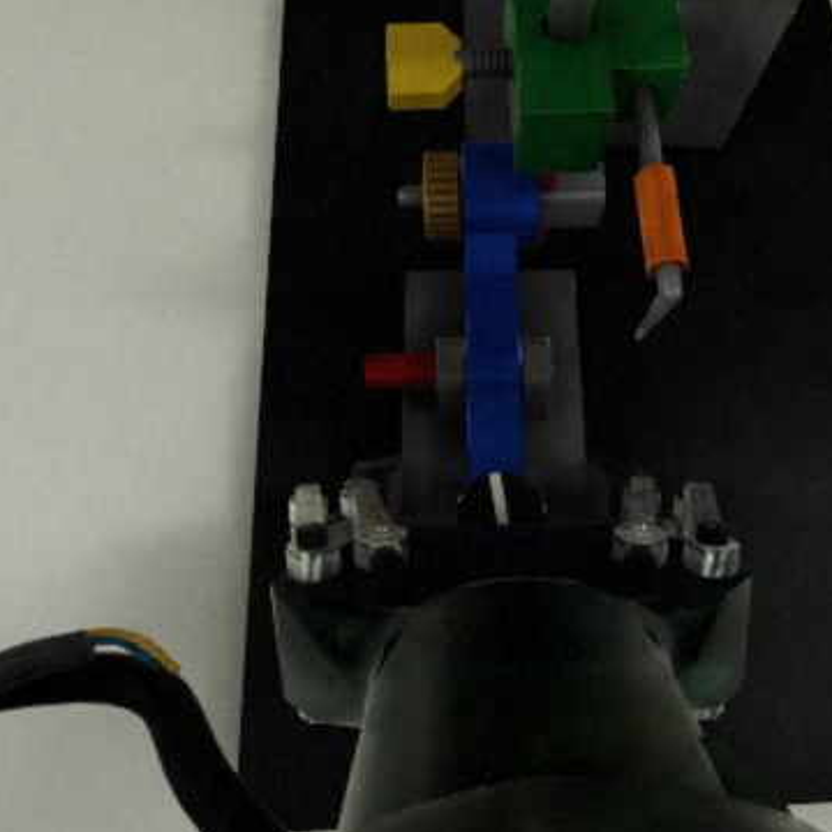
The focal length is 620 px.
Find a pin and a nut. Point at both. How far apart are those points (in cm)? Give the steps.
Pin: pixel (426, 368), depth ~ 20.7 cm
Nut: pixel (440, 225), depth ~ 20.7 cm
Offset in the image plane ~ 4.8 cm
Depth offset = 20.7 - 20.7 = 0.0 cm
Straight-line distance = sqrt(offset in the image plane**2 + depth offset**2) = sqrt(4.8**2 + 0.0**2) = 4.8 cm
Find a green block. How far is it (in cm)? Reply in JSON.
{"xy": [615, 61], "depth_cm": 15.0}
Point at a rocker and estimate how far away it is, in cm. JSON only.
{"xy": [493, 347], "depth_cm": 20.6}
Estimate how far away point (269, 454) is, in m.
0.245
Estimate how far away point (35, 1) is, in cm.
34.5
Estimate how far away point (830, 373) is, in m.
0.257
